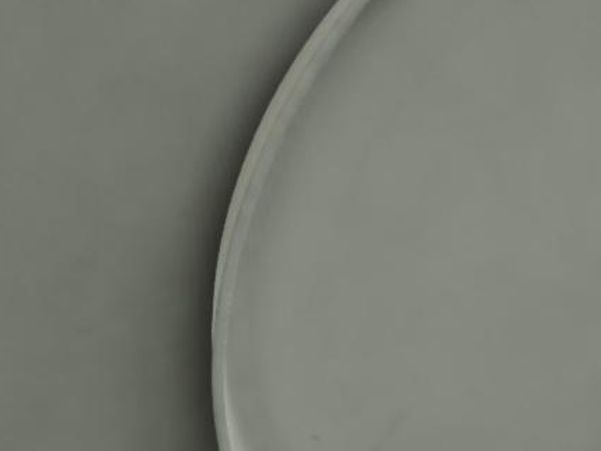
What's the camera's distance to the spot at pixel (94, 80) (cm)? Roughly is fine. The distance from the camera to the spot at pixel (94, 80) is 17 cm.
Does the spot at pixel (397, 142) appear closer to the camera than the spot at pixel (251, 189) in this picture? no
Which has the larger distance to the camera, the spot at pixel (109, 133) or the spot at pixel (555, 265)? Comparing the spot at pixel (555, 265) and the spot at pixel (109, 133), the more distant object is the spot at pixel (555, 265).
What distance is the spot at pixel (437, 282) from the camera at (cm)? Roughly is fine. The picture puts the spot at pixel (437, 282) at a depth of 22 cm.
What depth would a depth sensor at the camera report for the spot at pixel (292, 216) (cm)? Roughly is fine. The estimated depth of the spot at pixel (292, 216) from the camera is 19 cm.
Straight-line distance, the spot at pixel (94, 80) to the spot at pixel (397, 142) (cm)? Roughly is fine. A straight line from the spot at pixel (94, 80) to the spot at pixel (397, 142) would be 6 cm long.
